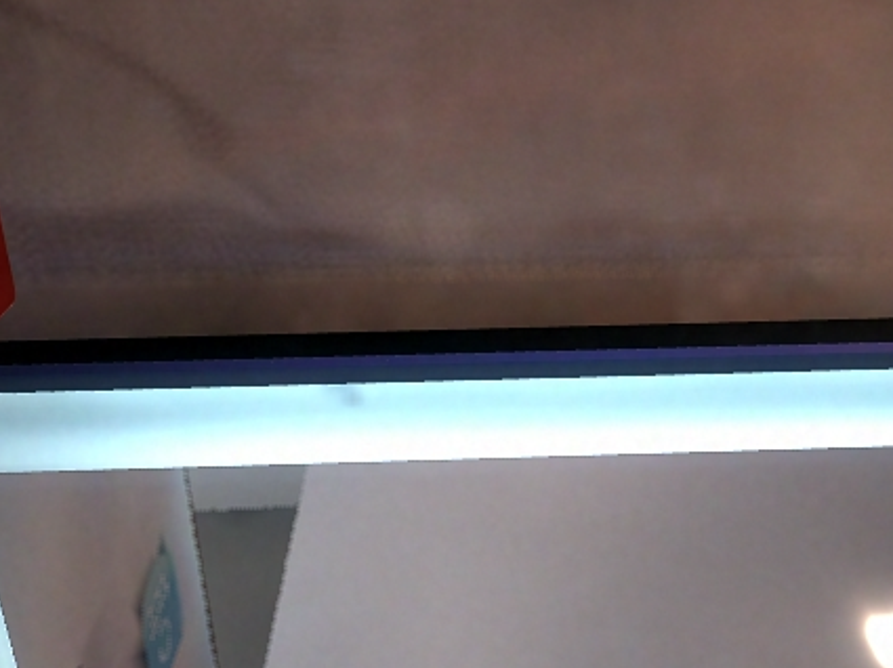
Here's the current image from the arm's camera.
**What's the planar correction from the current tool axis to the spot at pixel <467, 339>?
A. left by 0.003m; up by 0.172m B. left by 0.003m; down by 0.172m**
B.

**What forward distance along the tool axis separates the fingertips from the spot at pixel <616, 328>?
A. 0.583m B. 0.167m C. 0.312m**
C.

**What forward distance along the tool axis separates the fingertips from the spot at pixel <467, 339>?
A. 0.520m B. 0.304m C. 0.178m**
B.

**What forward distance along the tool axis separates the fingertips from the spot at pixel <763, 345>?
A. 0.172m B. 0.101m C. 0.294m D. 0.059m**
C.

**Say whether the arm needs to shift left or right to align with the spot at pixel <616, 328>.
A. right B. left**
A.

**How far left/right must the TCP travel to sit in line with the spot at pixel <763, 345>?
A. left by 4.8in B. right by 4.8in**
B.

